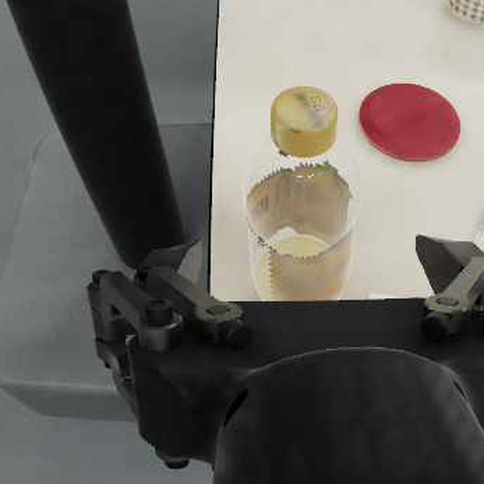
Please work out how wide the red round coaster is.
Something like 89 mm.

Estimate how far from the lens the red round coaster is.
I'd say 468 mm.

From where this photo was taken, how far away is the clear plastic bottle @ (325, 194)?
Estimated at 259 mm.

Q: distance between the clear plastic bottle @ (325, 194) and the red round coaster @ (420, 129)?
Best guess: 236 mm.

